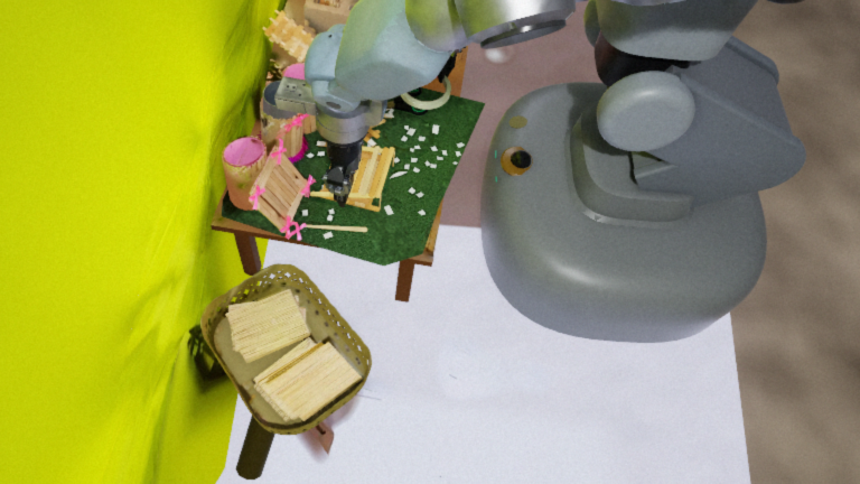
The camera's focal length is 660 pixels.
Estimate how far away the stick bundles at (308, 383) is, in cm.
101.9
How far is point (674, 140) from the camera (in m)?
1.08
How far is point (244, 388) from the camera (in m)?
1.05
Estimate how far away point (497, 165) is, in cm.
133.6
